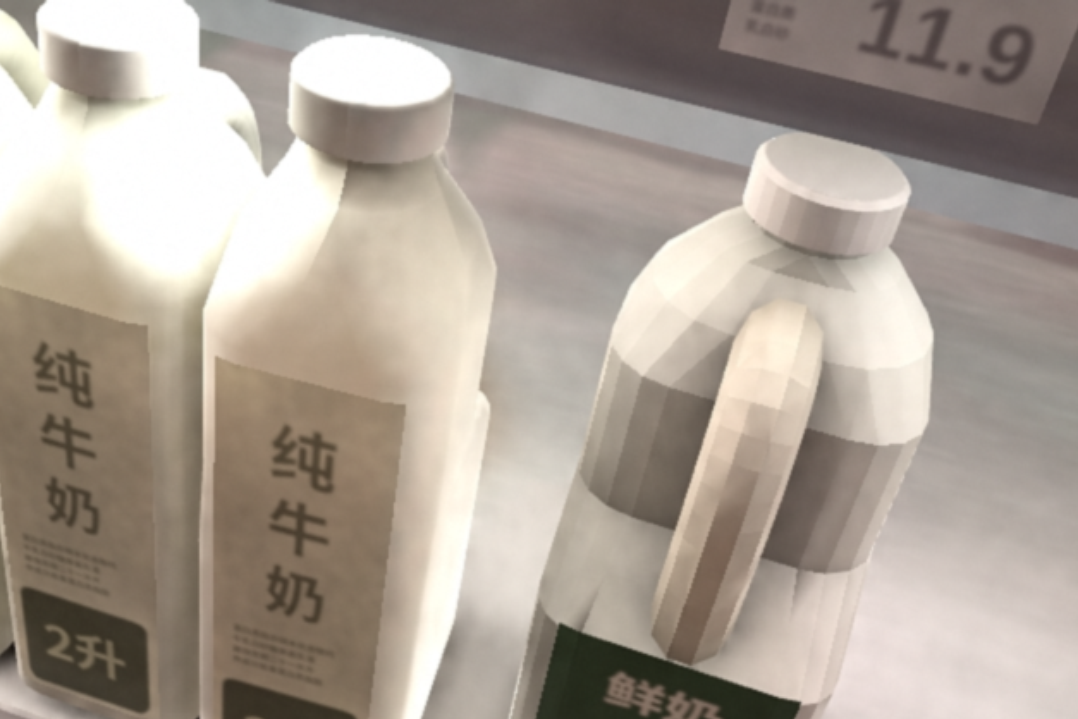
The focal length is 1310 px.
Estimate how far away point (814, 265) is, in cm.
35.1
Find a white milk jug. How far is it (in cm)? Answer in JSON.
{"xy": [733, 448], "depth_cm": 34.0}
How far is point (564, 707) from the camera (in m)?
0.409
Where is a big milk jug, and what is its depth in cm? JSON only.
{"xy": [358, 284], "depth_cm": 31.4}
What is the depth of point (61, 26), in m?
0.320
